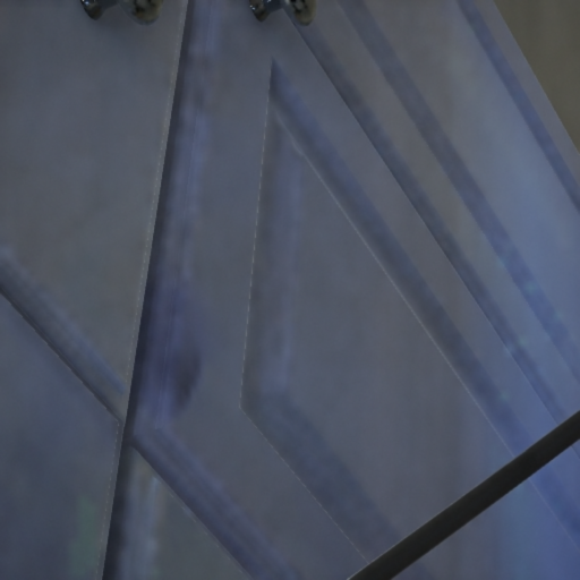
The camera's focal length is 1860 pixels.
camera to pixel column 451, row 249 distance pls
108.2 cm
Estimate how far from the lens pixel column 574, row 392 is.
121.7 cm
depth from camera for pixel column 431, row 542
22.2 cm
